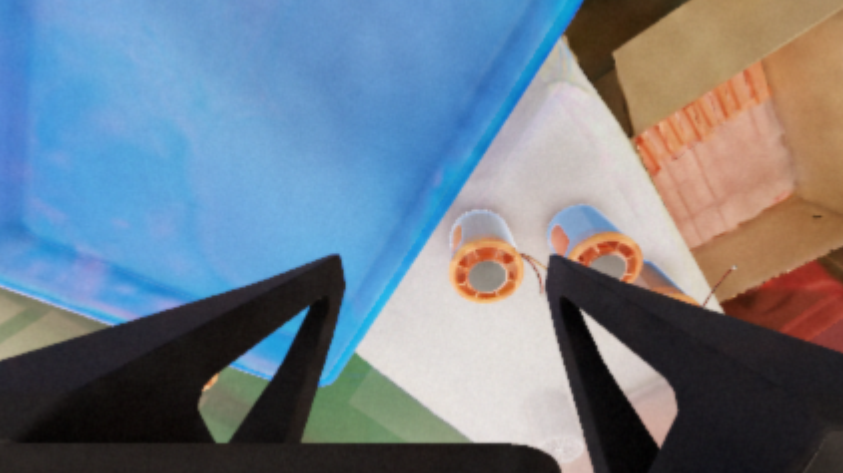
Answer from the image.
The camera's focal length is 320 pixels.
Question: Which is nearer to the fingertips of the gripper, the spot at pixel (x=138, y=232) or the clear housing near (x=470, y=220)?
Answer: the clear housing near (x=470, y=220)

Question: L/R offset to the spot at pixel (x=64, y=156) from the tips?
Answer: left by 9.2 in

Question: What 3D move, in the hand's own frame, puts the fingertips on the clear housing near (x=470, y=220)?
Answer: right by 0.7 in / down by 2.2 in / forward by 5.8 in

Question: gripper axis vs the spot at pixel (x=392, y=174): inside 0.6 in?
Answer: no

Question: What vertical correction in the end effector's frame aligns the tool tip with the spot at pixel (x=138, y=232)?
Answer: down by 1.6 in

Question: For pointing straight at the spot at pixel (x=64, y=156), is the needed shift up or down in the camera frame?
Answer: up

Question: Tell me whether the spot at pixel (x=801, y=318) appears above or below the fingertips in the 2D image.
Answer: below

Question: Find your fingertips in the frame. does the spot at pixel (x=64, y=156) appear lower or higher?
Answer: higher

